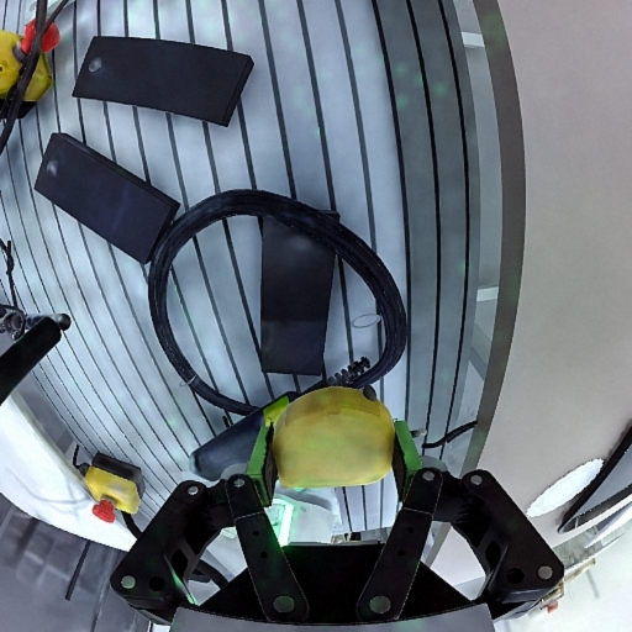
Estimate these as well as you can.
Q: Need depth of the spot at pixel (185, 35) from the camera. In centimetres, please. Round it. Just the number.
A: 16
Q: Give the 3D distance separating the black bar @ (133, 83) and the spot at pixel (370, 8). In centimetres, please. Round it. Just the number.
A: 20
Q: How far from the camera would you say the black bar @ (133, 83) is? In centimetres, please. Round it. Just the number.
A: 16
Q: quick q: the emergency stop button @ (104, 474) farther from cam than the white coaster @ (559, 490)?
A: yep
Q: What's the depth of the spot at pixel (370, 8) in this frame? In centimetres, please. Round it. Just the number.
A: 16
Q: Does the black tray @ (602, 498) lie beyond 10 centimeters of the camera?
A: yep
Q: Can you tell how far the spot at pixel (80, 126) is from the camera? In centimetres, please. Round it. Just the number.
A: 19
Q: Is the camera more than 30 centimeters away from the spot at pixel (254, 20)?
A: nope
